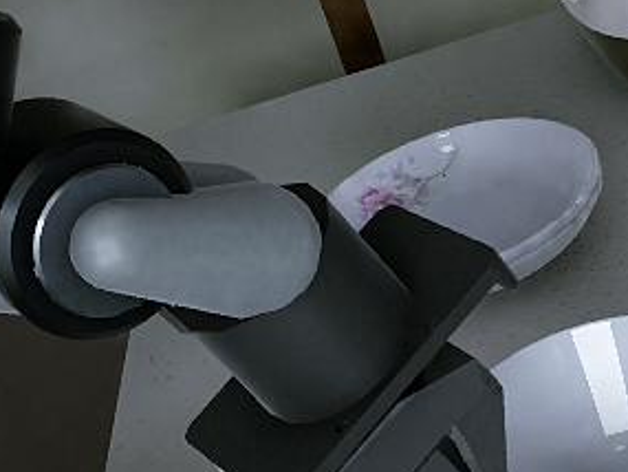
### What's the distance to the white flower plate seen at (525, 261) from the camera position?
803 mm

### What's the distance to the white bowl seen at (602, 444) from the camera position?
646 mm

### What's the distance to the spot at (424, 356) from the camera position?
507 mm

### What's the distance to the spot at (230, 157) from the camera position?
1082 mm

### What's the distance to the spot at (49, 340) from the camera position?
1218 mm

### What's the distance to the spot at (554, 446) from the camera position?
645 mm

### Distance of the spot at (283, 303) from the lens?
482 mm

